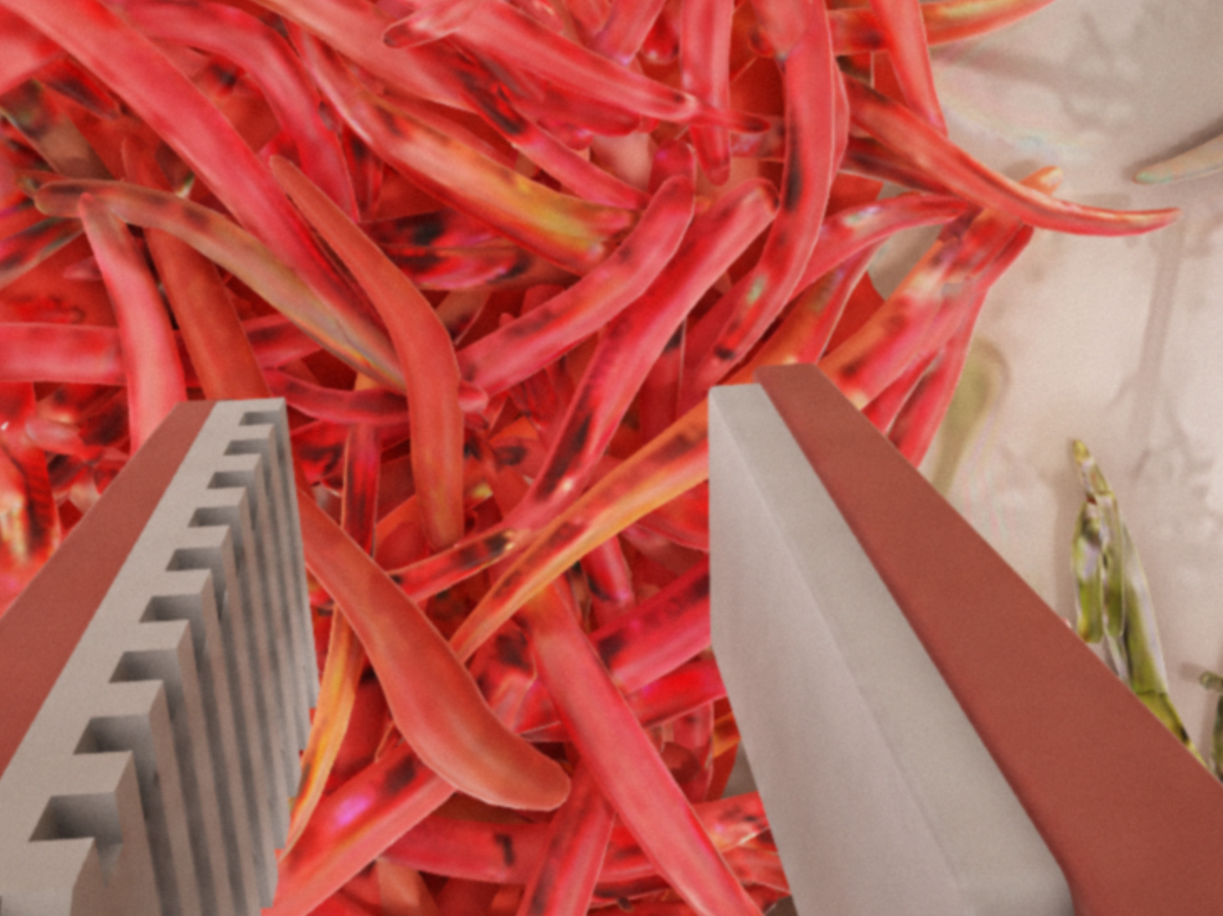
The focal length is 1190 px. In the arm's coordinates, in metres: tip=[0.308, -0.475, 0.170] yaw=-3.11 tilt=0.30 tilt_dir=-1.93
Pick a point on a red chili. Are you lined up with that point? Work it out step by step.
Red chili: pixel (414, 648)
Spot straight below the gripper: (423, 388)
Error right in the image ≈ -0.004 m
Error up in the image ≈ -0.034 m
Image right, in the arm's axes = (cos(yaw), sin(yaw)) = (cos(-3.11), sin(-3.11)) = (-1.000, -0.032)
Image up, in the arm's axes = (-sin(yaw), cos(yaw)) = (0.032, -1.000)
Move = error right × image right + error up × image up = -0.004 × (-1.000, -0.032) + (-0.034) × (0.032, -1.000) = (0.003, 0.034) m
Goal = tip + move = (0.308, -0.475) + (0.003, 0.034) = (0.311, -0.441) m
Distance to move = √(0.003² + 0.034²) = 0.034 m
Lined up (within 0.02 m)? 0.034 ≥ 0.02, so no
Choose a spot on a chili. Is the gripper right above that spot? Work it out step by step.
Chili: pixel (791, 223)
Spot straight below the gripper: (423, 388)
Error right in the image ≈ 0.063 m
Error up in the image ≈ 0.022 m
Image right, in the arm's axes = (cos(yaw), sin(yaw)) = (cos(-3.11), sin(-3.11)) = (-1.000, -0.032)
Image up, in the arm's axes = (-sin(yaw), cos(yaw)) = (0.032, -1.000)
Move = error right × image right + error up × image up = 0.063 × (-1.000, -0.032) + 0.022 × (0.032, -1.000) = (-0.062, -0.024) m
Goal = tip + move = (0.308, -0.475) + (-0.062, -0.024) = (0.246, -0.499) m
Distance to move = √((-0.062)² + (-0.024)²) = 0.066 m
Lined up (within 0.02 m)? 0.066 ≥ 0.02, so no
